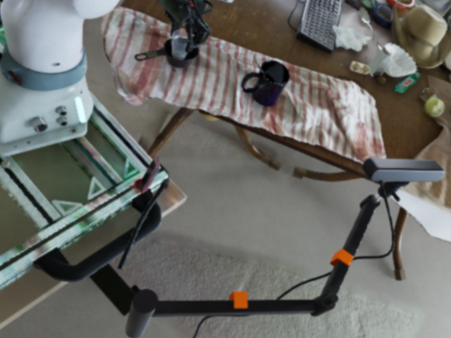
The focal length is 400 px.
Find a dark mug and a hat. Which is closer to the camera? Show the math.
Dark mug: at (275, 74), depth ≈ 113.0 cm
Hat: at (415, 39), depth ≈ 150.0 cm
Compare the depths: 113.0 < 150.0
Answer: dark mug
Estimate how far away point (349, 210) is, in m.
2.134
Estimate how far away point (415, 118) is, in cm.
138.3
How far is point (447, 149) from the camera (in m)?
1.354
